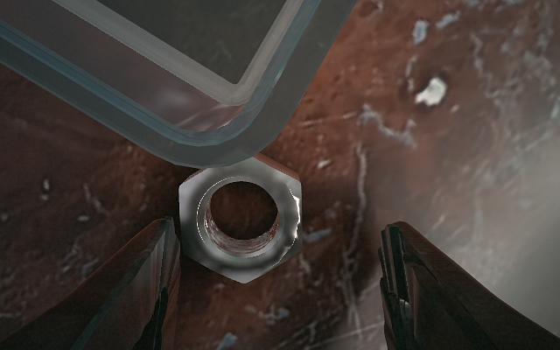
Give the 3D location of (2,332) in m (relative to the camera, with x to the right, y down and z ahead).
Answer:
(-0.063, 0.036, 0.109)

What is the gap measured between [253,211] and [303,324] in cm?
2.9

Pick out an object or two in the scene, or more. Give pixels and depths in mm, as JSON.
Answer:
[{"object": "silver nut", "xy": [250, 258], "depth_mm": 94}]

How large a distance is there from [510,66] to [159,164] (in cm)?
7.7

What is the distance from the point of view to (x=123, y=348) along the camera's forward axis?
0.065 meters

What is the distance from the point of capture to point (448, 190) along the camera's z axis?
0.105 m

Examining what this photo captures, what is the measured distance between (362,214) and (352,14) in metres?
0.042

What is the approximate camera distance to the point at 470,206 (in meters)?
0.106

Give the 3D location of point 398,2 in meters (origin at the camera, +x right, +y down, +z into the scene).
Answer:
(0.024, -0.035, 0.099)

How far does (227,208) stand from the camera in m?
0.105

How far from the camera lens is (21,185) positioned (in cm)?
10.4

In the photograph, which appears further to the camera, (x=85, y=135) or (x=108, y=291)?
(x=85, y=135)

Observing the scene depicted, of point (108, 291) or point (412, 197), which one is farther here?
point (412, 197)

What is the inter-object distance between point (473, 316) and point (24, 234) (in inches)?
3.63

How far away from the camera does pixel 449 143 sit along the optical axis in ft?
0.340

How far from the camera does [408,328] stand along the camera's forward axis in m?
0.087

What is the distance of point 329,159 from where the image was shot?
0.104 meters

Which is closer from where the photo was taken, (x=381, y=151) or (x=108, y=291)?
(x=108, y=291)
